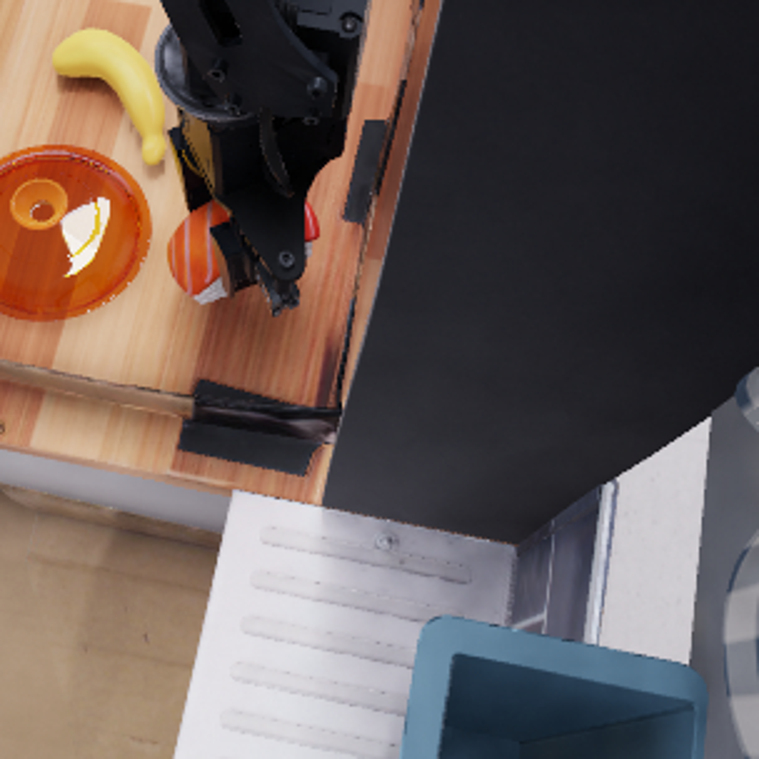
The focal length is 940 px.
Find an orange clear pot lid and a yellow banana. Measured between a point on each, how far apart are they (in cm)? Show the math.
Orange clear pot lid: at (8, 243), depth ≈ 39.0 cm
Yellow banana: at (146, 98), depth ≈ 40.8 cm
Gap in the image plane ≈ 8.7 cm
Depth gap = 40.8 − 39.0 = 1.8 cm
Straight-line distance = √(gap in the image plane² + depth gap²) = √(8.7² + 1.8²) = 8.9 cm
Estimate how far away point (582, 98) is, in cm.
12.6
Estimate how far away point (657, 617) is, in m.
0.891
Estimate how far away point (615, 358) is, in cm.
19.5
